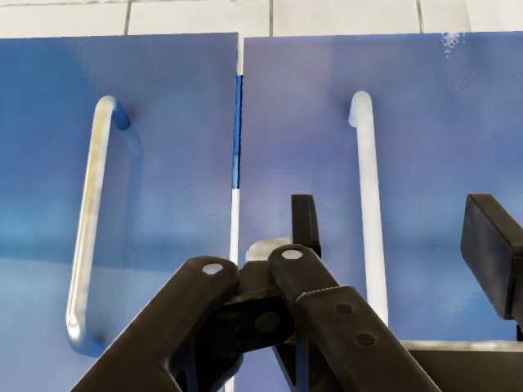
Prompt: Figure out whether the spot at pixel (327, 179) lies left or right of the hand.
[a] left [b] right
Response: [a] left

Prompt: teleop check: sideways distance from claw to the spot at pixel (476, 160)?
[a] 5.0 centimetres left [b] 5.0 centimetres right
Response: [b] 5.0 centimetres right

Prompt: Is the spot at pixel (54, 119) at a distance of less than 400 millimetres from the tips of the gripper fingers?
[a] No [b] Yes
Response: [b] Yes

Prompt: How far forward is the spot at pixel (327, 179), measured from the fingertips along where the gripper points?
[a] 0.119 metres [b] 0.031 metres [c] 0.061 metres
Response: [c] 0.061 metres

